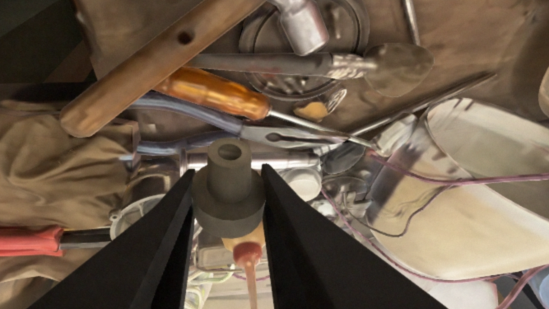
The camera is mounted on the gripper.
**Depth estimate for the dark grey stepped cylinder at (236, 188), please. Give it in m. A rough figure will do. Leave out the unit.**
0.09

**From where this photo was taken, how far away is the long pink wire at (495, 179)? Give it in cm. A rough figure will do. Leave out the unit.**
16

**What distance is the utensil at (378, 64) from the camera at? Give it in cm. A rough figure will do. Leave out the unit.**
17

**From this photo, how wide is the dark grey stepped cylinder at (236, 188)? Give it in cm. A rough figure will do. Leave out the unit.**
3

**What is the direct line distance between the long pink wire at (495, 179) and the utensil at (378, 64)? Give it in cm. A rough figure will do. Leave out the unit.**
10

